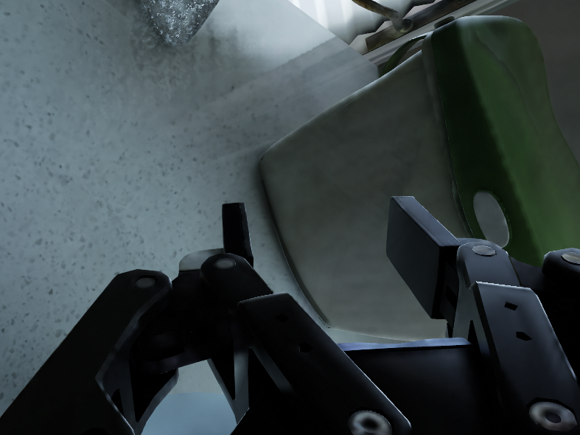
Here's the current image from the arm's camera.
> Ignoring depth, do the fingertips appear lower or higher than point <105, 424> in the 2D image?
higher
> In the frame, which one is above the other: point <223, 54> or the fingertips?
point <223, 54>
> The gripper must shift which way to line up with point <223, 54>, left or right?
left
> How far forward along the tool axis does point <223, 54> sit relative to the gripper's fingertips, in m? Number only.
0.386
